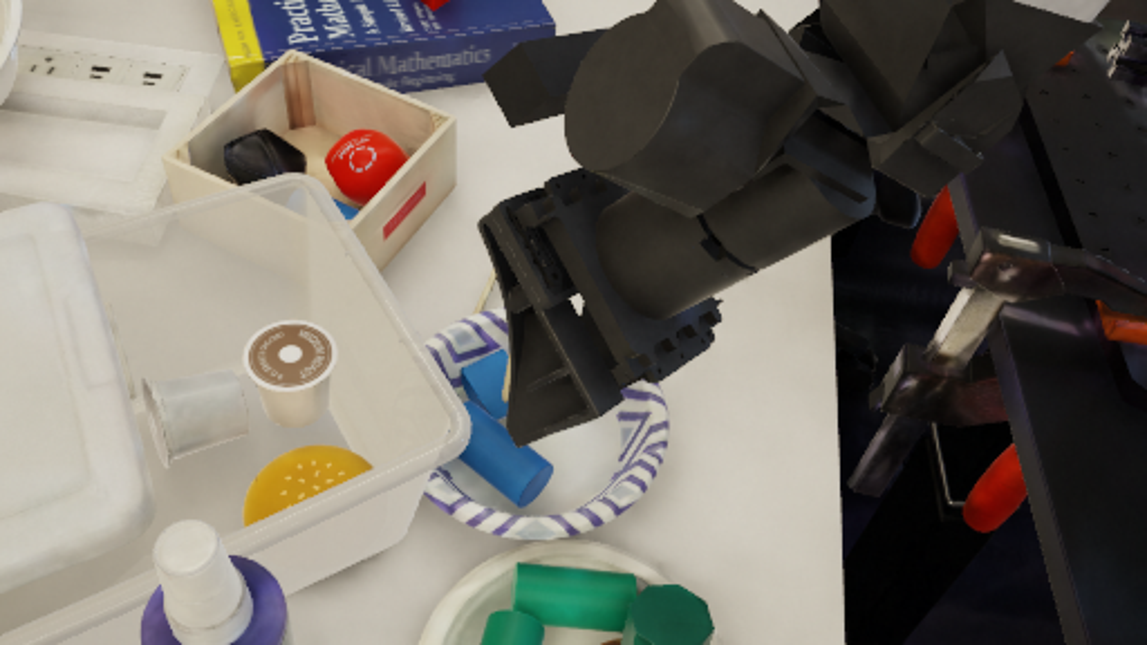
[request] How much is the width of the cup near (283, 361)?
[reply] 0.044 meters.
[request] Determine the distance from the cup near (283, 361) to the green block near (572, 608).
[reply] 0.202 meters.
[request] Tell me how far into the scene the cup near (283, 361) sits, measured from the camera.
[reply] 0.556 meters.
